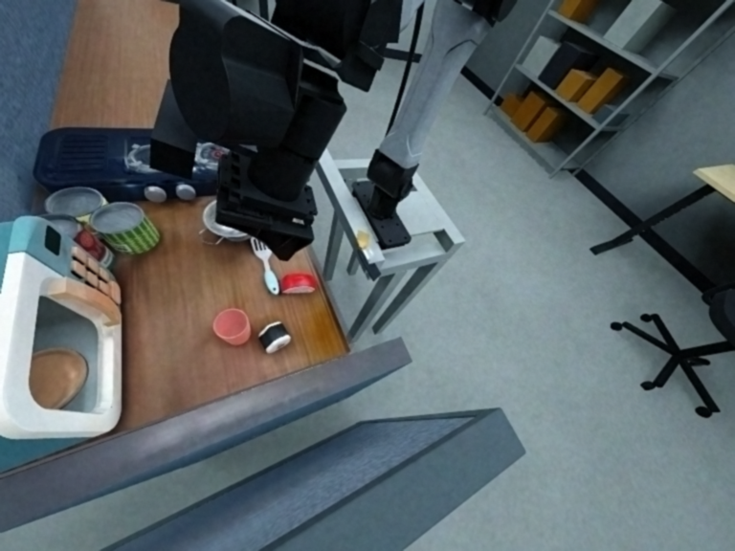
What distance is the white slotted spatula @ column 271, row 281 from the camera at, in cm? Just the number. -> 41.9
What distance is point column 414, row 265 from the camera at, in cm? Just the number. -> 61.7
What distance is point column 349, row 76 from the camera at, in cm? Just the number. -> 17.4
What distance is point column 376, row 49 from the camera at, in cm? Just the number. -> 17.7
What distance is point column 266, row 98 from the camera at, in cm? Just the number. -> 15.2
